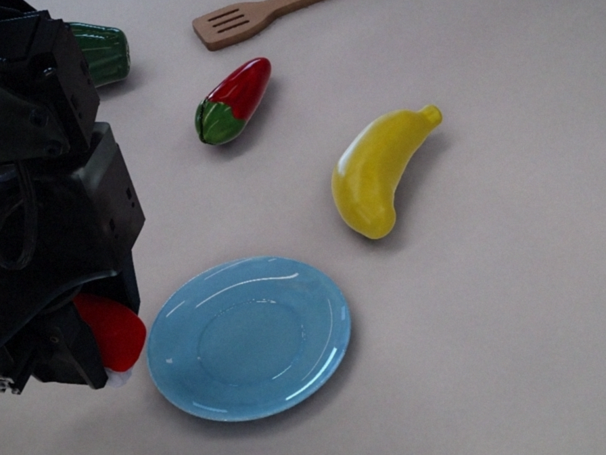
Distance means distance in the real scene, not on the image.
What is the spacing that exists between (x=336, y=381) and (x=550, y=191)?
15.2cm

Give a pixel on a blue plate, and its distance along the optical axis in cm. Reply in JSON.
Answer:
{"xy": [250, 330], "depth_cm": 42.8}

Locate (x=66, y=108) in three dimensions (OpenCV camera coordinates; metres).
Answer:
(-0.070, -0.035, 0.274)

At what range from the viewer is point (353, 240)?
18.18 inches

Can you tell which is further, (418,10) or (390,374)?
(418,10)

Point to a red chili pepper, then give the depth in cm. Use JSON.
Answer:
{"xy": [238, 97], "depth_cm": 52.3}

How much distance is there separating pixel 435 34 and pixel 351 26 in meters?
0.057

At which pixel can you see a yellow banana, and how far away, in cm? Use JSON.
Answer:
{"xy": [388, 158], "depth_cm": 46.0}

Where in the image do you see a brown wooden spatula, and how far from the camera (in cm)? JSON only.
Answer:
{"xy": [236, 30], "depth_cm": 60.7}

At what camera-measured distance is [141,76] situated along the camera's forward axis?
0.599 metres

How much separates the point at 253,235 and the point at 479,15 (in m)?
0.225

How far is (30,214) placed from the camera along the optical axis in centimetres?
28.0

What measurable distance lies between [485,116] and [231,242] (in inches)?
6.29

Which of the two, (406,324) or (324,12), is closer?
(406,324)

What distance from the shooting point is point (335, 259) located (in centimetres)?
45.4

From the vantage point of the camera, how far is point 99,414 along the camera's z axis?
410 mm

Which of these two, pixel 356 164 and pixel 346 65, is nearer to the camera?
pixel 356 164

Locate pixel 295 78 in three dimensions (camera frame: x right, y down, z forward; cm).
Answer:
(-0.5, -9.2, 56.9)

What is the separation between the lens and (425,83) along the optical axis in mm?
545

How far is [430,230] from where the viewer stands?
45.8 cm

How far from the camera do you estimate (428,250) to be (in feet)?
1.472
